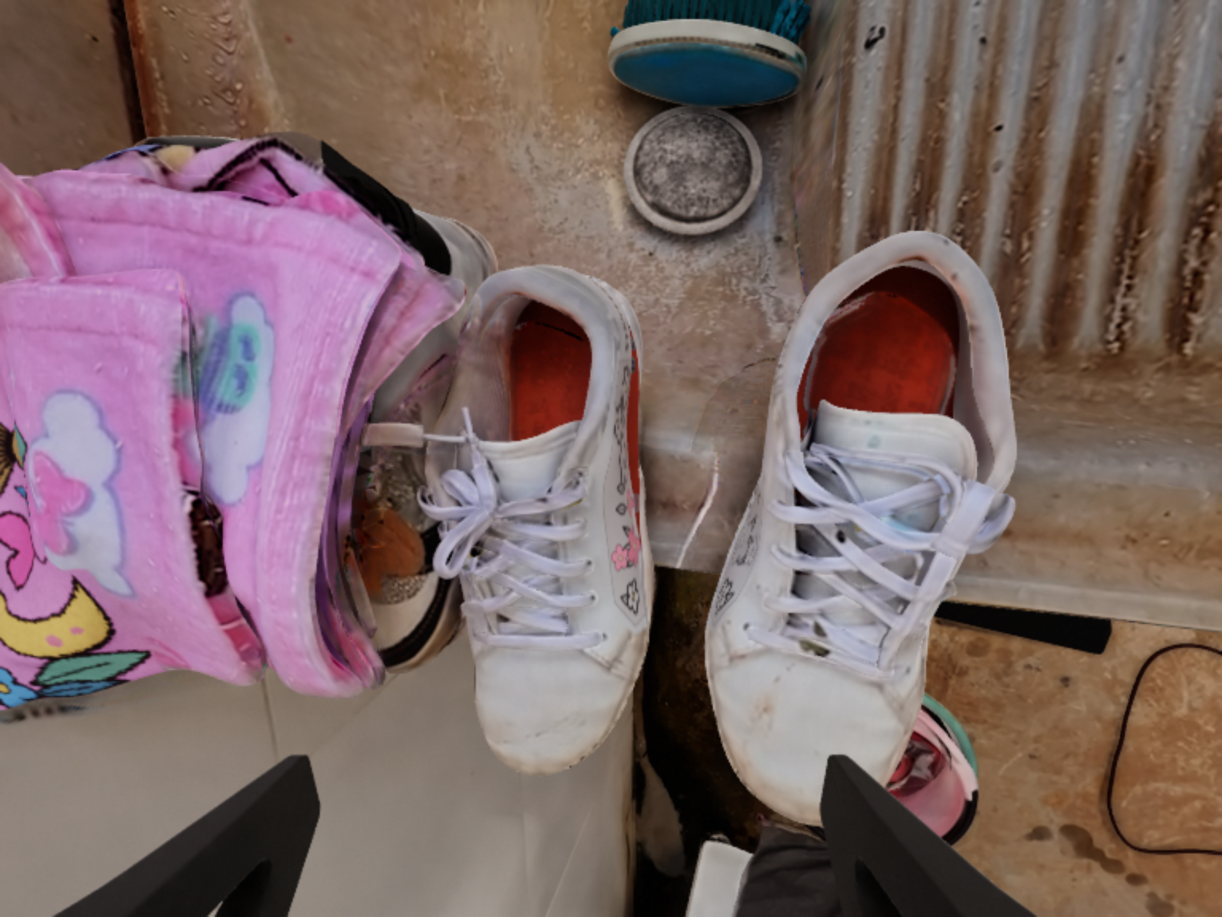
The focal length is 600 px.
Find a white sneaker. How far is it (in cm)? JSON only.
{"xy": [842, 581], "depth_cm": 19.6}
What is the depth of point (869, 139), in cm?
30.5
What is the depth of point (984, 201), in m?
0.283
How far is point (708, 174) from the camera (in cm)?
41.7
